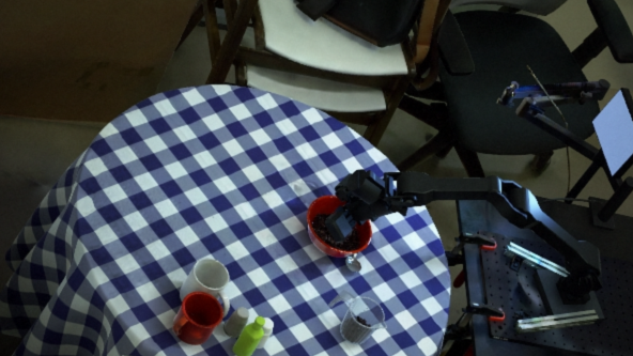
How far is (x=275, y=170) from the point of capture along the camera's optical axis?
14.793 feet

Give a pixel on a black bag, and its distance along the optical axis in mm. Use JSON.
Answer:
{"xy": [383, 26], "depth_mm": 5083}

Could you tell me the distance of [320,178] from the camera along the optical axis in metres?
4.55

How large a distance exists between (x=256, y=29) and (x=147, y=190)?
0.80 meters

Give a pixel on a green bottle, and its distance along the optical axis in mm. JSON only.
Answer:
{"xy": [247, 346], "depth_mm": 4102}

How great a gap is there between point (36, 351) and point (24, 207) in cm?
89.1

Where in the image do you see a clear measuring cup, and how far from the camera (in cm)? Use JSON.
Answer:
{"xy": [359, 333], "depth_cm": 423.3}

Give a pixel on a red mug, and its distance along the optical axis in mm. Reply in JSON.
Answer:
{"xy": [201, 325], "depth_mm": 4050}

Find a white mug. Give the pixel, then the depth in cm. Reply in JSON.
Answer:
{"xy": [217, 275], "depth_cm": 417.6}

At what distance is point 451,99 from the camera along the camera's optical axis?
208.25 inches

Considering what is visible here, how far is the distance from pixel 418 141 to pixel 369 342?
1611 mm

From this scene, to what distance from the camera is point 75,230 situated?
13.759ft

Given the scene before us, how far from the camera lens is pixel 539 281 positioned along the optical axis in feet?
14.86

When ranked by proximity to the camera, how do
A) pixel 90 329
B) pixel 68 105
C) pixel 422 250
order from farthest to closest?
pixel 68 105, pixel 422 250, pixel 90 329

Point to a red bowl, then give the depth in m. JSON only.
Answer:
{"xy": [321, 205], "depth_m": 4.446}

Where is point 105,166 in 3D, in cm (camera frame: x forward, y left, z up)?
(432.1, 47.8, 2.7)

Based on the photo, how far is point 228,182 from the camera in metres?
4.43

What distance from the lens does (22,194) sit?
16.870 ft

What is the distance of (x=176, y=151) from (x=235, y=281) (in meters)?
0.37

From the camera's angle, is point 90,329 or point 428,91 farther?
point 428,91

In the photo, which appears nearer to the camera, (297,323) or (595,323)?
(297,323)

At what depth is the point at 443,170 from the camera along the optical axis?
5.79 meters

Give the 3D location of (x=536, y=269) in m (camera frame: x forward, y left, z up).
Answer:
(4.571, -0.525, -0.220)
